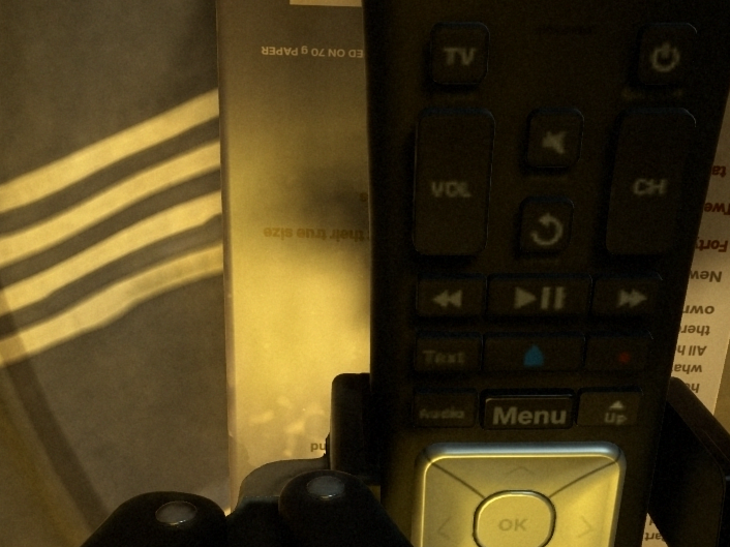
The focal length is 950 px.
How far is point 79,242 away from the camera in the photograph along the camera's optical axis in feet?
0.699

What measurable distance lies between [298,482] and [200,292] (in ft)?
0.365

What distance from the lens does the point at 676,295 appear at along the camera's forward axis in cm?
14.0

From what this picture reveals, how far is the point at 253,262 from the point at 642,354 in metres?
0.081

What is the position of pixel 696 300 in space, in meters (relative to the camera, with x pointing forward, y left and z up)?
(0.193, -0.068, -0.005)

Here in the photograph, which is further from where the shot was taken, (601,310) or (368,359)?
(368,359)

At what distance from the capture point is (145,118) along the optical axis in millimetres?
206

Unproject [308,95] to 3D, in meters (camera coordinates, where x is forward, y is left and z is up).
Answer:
(0.175, 0.010, 0.033)

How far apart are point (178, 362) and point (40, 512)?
59mm

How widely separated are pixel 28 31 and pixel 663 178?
13.4cm

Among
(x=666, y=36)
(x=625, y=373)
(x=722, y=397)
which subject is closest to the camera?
(x=666, y=36)

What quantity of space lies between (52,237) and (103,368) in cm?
3.5

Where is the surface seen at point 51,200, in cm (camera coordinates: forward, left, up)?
(20.6, 6.9, 1.6)

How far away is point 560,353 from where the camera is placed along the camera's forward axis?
0.459 feet

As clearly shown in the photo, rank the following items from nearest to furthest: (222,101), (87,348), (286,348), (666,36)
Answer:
(666,36), (222,101), (286,348), (87,348)

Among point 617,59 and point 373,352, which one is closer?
point 617,59

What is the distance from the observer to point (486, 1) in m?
0.119

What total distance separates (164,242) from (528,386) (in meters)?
0.108

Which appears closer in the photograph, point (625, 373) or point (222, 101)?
point (625, 373)

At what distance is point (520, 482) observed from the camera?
152 millimetres

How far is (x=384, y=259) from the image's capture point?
13.7 cm

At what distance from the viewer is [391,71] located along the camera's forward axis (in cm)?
12.4

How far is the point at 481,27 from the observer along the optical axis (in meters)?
0.119
